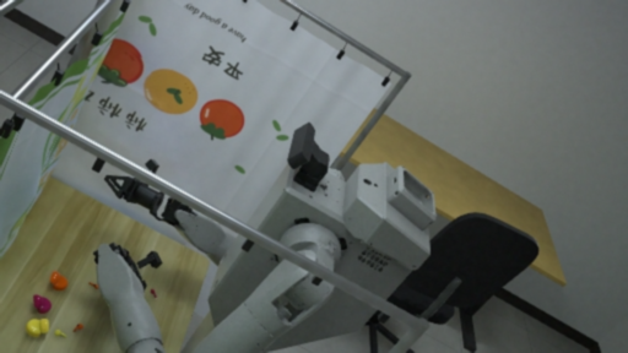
What depth would a depth sensor at the camera report for the spot at [335, 220] in m? Answer in a sentence.
Looking through the camera, the spot at [335, 220] is about 1.81 meters away.

Find the depth of the yellow charging case located at [37, 329]. Measure in m. Answer in a sentence.
The yellow charging case located at [37, 329] has a depth from the camera of 1.94 meters.

Which of these is closer to the viewer: the spot at [60, 235] or the spot at [480, 234]? Answer in a sentence.
The nearer to the camera, of the spot at [60, 235] and the spot at [480, 234], is the spot at [60, 235].

Tell me the distance between the camera and the spot at [398, 213]. Measure in m. Answer in a sentence.
From the viewpoint of this photo, the spot at [398, 213] is 1.81 meters away.

Could you tell me how far apart the spot at [398, 213] and the yellow charging case located at [37, 329] really are in m? Answer in a sentence.
The actual distance between the spot at [398, 213] and the yellow charging case located at [37, 329] is close to 0.98 meters.

Between the spot at [357, 261] and the spot at [135, 256], what's closest to the camera? Answer in a sentence.
Between the spot at [357, 261] and the spot at [135, 256], the one more in the foreground is the spot at [357, 261].

